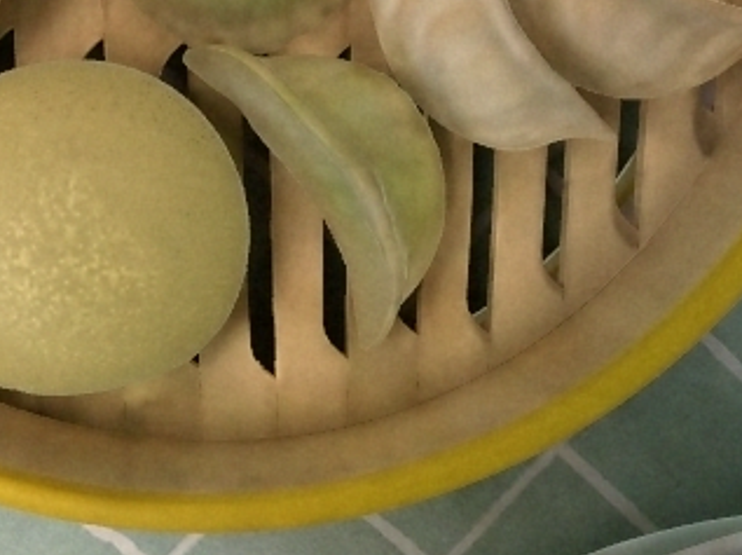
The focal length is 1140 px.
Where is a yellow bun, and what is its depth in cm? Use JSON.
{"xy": [57, 244], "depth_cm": 15.8}
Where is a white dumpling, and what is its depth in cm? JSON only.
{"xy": [502, 106], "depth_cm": 18.6}
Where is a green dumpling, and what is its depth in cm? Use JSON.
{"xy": [335, 101], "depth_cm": 17.9}
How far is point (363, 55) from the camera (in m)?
0.198
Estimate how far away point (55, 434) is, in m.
0.197
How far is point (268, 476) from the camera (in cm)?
19.2
